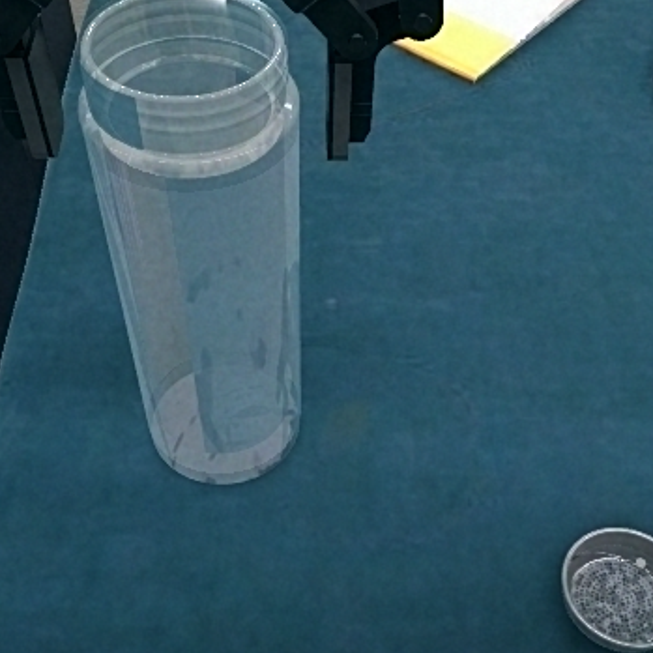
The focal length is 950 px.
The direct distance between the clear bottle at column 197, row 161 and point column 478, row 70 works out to 37 cm.
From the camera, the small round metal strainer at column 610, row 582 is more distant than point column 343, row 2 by 11 cm.
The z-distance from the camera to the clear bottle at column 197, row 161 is 28 cm.
